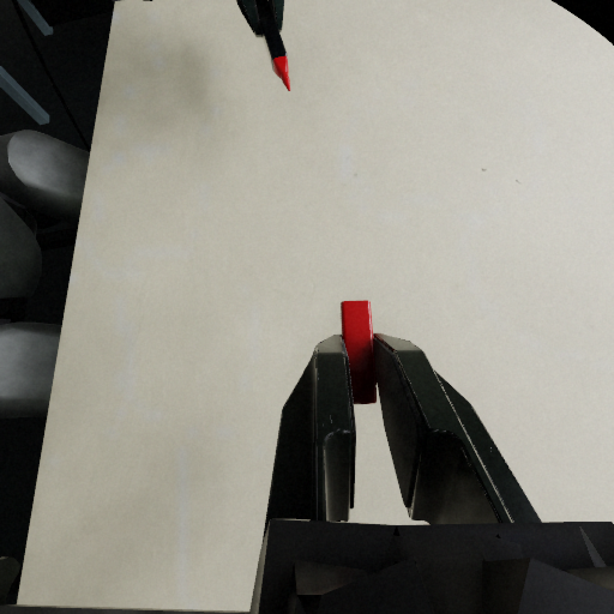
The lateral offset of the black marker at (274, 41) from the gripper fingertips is 43 millimetres to the left.
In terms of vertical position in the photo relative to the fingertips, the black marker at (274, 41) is further up.
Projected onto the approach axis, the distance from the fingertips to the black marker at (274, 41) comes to 139 millimetres.
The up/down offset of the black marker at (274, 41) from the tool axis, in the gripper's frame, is 118 millimetres up.
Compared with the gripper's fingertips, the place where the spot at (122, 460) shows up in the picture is lower.
